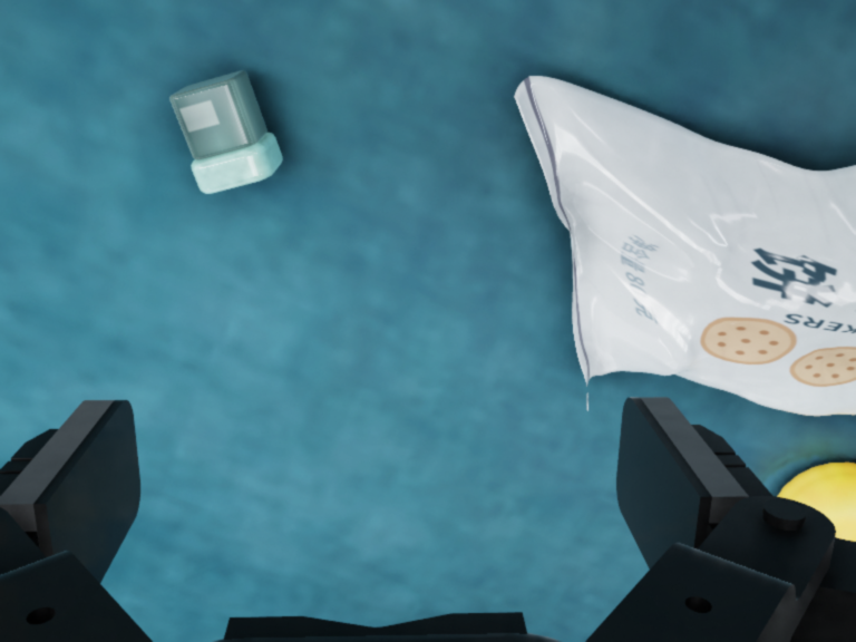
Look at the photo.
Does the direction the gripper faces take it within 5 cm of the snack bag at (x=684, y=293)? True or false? False
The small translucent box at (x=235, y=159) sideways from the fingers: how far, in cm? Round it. Left by 5 cm
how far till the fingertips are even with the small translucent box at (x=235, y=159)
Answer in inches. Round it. 5 in
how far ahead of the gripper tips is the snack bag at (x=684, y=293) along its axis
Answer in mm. 111 mm
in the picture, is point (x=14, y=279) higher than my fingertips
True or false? True
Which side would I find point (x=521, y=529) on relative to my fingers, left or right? Right
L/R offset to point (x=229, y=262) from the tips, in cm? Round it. Left by 6 cm
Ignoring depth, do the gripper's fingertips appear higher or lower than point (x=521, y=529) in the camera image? Higher
